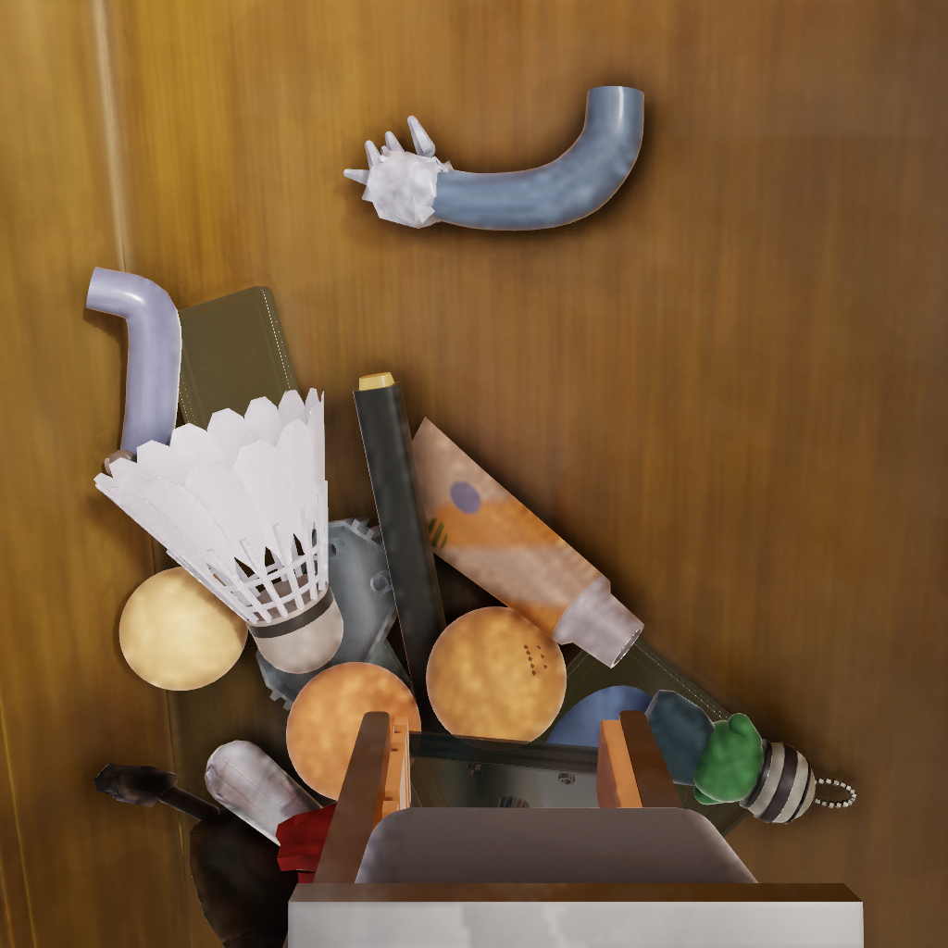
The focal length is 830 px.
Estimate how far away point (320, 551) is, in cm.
23.3
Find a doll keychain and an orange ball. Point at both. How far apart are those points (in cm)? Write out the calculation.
Doll keychain: pixel (707, 749), depth ≈ 20.9 cm
Orange ball: pixel (504, 653), depth ≈ 21.3 cm
Difference in the image plane ≈ 5.6 cm
Depth difference = 21.3 - 20.9 = 0.4 cm
Distance = √(difference in the image plane² + depth difference²) = √(5.6² + 0.4²) = 5.6 cm
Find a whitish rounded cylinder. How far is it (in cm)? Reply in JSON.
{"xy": [252, 774], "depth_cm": 27.2}
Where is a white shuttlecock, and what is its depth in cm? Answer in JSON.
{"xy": [239, 498], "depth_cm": 20.5}
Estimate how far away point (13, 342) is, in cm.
23.0
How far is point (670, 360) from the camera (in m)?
0.21
